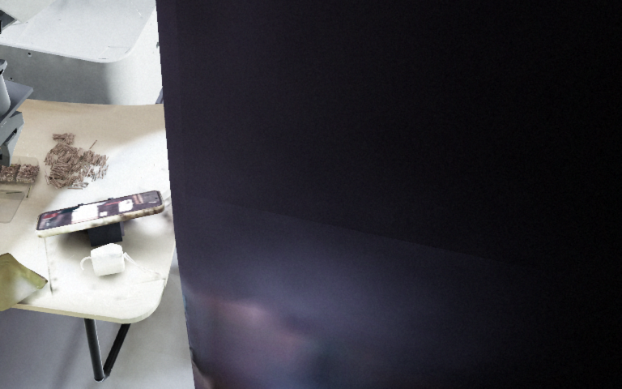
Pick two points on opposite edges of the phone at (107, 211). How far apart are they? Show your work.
Real span ≈ 15.8 cm
Edges: (35, 226), (163, 200)
Apparent span = √((163 - 35)² + (226 - 200)²) = 131 px
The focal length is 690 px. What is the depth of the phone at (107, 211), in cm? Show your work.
Distance = focal length × real span / apparent span = 690 × 15.8 / 131 = 83.2 cm
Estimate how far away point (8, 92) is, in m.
0.85
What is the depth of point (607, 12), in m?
0.42
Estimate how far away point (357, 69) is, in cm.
48.9
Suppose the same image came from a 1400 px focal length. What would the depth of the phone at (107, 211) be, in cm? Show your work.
Distance = focal length × real span / apparent span = 1400 × 15.8 / 131 = 168.9 cm
